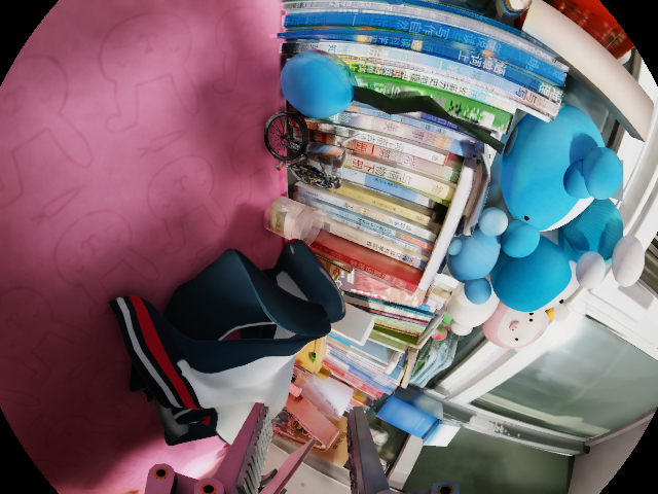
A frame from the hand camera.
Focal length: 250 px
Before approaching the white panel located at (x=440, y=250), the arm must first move 0.15 m right and 0.07 m up.
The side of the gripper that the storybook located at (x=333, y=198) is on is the right.
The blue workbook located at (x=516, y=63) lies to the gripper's right.
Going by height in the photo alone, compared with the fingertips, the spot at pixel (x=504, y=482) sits lower.
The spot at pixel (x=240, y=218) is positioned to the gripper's left.
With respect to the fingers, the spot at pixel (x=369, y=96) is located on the right.
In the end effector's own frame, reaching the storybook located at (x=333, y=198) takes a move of 0.02 m right, 0.14 m up and 0.26 m forward.
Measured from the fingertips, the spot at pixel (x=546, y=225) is 0.30 m away.
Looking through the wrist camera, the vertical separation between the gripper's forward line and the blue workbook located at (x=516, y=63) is 0.24 m up.
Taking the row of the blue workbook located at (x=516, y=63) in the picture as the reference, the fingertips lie below it.
